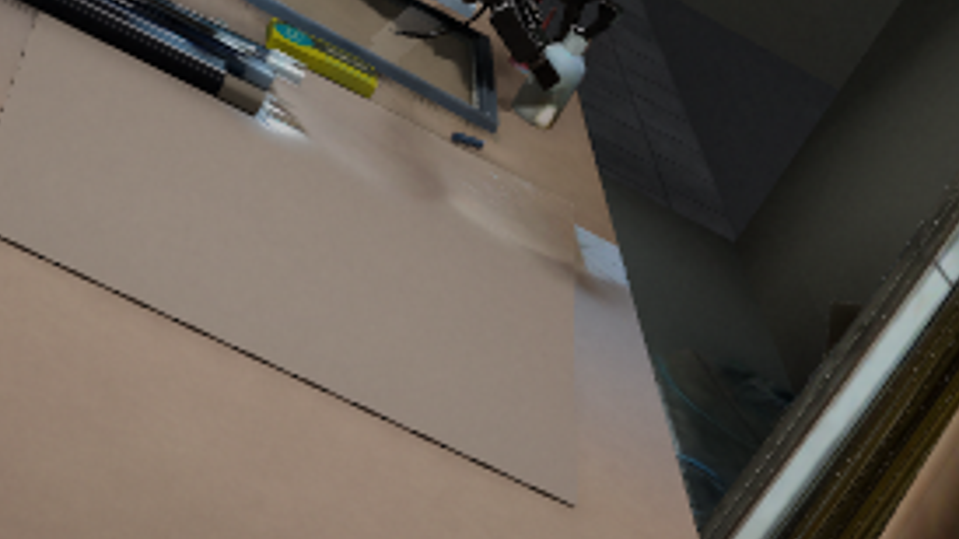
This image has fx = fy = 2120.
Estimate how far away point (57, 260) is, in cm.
142.5
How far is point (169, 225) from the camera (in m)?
1.564
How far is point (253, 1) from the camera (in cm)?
208.0
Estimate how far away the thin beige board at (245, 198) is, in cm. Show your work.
True size ≈ 50.7 cm
Edge pixels: (10, 88), (573, 352)
Size in the image = sqrt((573 - 10)^2 + (352 - 88)^2) = 622 px
Depth = focal length * true size / size in the image = 2120 * 50.7 / 622 = 172.8 cm
